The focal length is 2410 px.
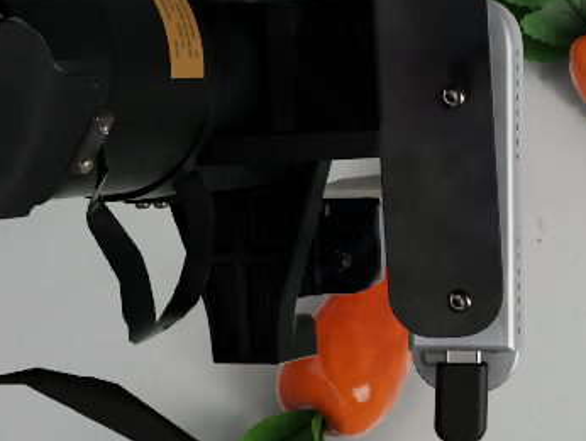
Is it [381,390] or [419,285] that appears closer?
[419,285]

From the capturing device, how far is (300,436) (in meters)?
0.81

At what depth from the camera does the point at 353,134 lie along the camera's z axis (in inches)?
20.98

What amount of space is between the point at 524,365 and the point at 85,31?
0.37 metres

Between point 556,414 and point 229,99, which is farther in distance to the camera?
point 556,414

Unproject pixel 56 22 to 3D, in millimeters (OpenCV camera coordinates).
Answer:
(-48, -40, 491)

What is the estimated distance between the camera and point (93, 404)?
0.57 meters

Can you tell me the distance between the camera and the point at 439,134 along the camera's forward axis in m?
0.53

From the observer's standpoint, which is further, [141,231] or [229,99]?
[141,231]

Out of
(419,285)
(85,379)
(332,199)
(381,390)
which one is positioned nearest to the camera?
(419,285)

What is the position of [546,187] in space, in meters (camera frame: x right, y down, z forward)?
(0.089, -0.012, 0.854)

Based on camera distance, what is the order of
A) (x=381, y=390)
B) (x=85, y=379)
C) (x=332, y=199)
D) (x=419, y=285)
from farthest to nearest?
(x=381, y=390) > (x=332, y=199) > (x=85, y=379) > (x=419, y=285)

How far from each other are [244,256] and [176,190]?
0.175ft

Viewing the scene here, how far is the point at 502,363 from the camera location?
54.1cm

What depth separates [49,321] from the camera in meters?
0.83

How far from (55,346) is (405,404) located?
0.12 metres

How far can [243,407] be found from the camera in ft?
2.71

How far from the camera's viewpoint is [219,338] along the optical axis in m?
0.61

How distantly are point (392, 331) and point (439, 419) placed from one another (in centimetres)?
26.4

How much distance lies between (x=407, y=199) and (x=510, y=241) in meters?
0.03

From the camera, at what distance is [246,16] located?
556 mm

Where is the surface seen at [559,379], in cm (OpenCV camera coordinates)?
(9.2, 5.5, 83.3)
